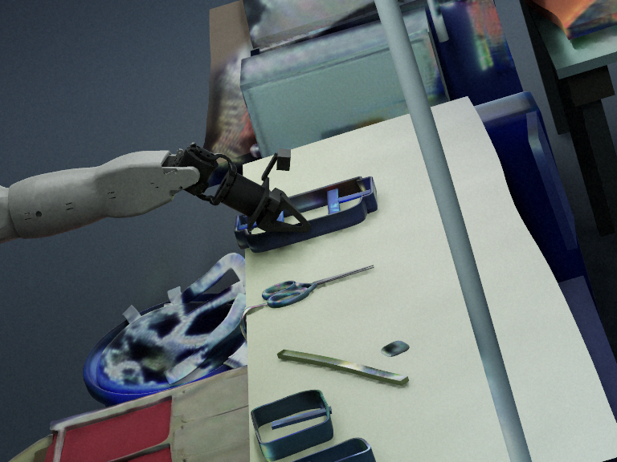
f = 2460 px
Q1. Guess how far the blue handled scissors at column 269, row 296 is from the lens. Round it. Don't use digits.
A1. Three hundred ninety-eight centimetres.

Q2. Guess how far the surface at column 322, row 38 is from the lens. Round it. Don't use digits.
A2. Five hundred sixty-one centimetres.

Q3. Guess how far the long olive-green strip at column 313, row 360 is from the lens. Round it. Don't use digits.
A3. Three hundred sixty-eight centimetres.

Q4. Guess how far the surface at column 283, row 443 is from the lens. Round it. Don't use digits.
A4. Three hundred forty-one centimetres.

